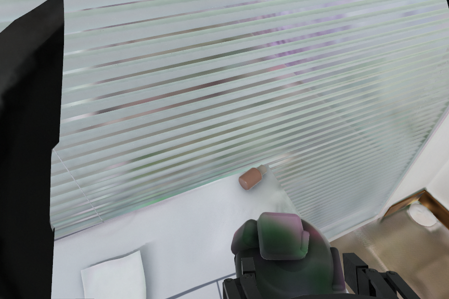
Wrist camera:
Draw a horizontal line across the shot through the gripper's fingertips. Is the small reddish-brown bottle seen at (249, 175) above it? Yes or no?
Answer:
Yes.
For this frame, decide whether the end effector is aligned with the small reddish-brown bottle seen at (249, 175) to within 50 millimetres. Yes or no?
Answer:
Yes.
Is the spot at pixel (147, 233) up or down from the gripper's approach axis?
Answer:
In the tool frame, pointing straight at the spot at pixel (147, 233) requires the gripper to move down.
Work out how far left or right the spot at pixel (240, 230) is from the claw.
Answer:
Measured left/right from the fingertips, the spot at pixel (240, 230) sits 37 millimetres left.
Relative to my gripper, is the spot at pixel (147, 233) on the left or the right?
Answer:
The lateral correction needed for the spot at pixel (147, 233) is to the left.
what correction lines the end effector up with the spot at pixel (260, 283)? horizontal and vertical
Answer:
For a straight-on approach to the spot at pixel (260, 283), shift the end effector 23 millimetres left and 26 millimetres down.
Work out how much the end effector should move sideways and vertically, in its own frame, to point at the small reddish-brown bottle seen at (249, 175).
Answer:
The in-plane displacement from the gripper axis to the small reddish-brown bottle seen at (249, 175) amounts to 10 millimetres left and 25 millimetres up.
